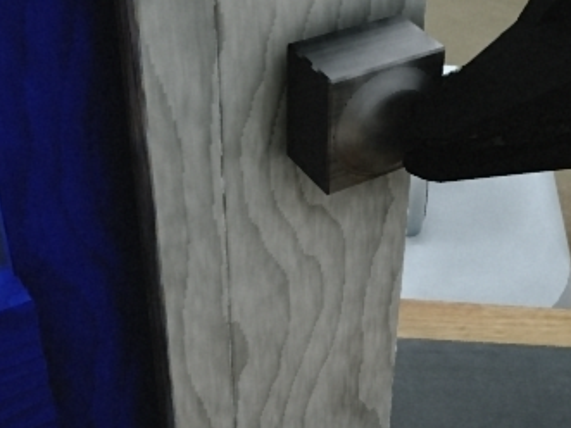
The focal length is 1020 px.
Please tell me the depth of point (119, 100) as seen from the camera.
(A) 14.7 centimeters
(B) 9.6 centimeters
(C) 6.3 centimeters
A

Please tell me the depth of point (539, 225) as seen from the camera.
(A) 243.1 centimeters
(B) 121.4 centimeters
B

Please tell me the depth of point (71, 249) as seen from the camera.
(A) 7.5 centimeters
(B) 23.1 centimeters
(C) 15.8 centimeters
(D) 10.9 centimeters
C

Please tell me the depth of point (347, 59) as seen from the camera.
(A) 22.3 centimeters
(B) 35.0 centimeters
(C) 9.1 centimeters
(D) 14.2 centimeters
D

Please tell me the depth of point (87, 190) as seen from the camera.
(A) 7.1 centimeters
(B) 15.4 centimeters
B

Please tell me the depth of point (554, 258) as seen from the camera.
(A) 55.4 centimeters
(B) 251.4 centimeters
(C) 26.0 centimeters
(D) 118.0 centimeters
D

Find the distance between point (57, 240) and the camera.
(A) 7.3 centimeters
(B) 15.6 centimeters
B

